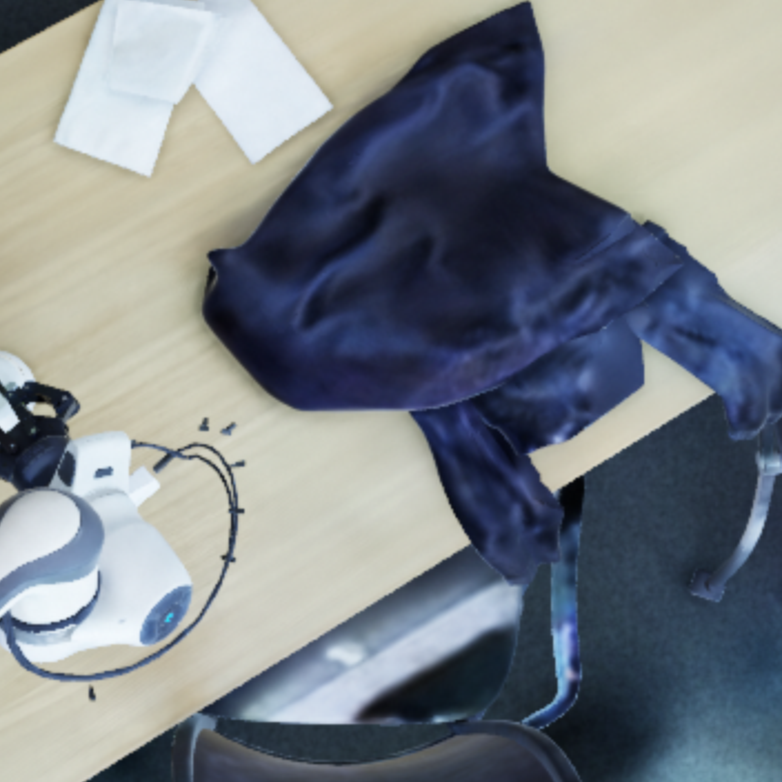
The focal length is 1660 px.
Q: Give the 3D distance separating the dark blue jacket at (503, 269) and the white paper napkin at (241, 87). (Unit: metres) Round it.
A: 0.4 meters
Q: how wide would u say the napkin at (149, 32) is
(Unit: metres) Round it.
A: 0.1 meters
